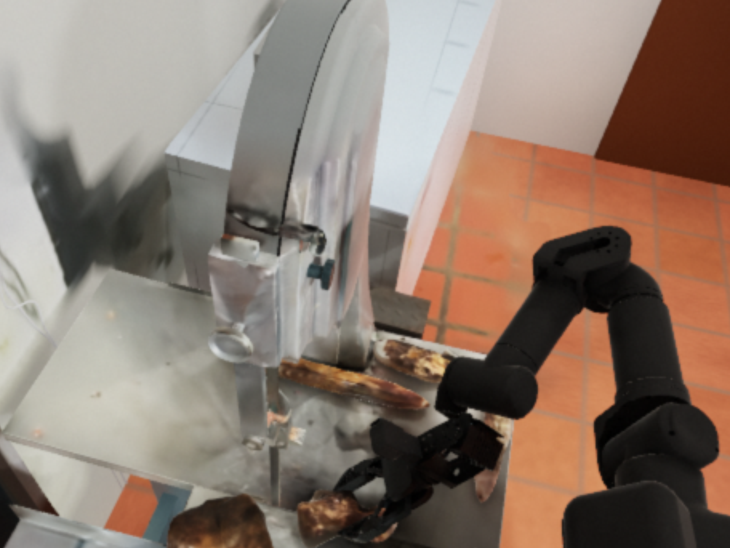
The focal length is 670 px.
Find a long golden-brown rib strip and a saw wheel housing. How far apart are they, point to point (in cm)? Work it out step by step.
Long golden-brown rib strip: at (341, 386), depth ≈ 122.5 cm
Saw wheel housing: at (330, 140), depth ≈ 61.1 cm
Difference in the image plane ≈ 26.8 cm
Depth difference = 122.5 - 61.1 = 61.4 cm
Straight-line distance = √(difference in the image plane² + depth difference²) = √(26.8² + 61.4²) = 67.0 cm
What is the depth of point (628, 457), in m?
0.838
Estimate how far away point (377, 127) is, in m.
0.756
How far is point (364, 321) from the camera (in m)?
1.220
